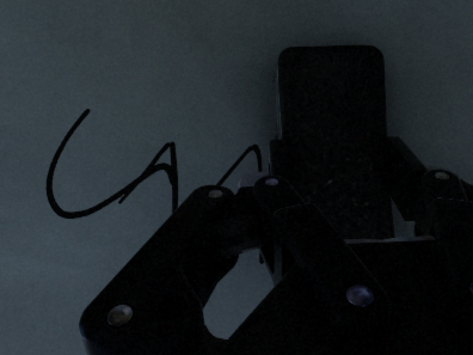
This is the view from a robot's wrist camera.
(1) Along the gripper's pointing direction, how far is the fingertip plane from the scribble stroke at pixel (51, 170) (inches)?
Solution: 0.8 inches
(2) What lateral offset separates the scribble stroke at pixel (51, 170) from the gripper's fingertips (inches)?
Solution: left by 5.6 inches
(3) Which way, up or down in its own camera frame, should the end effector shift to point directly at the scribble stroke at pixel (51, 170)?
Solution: down
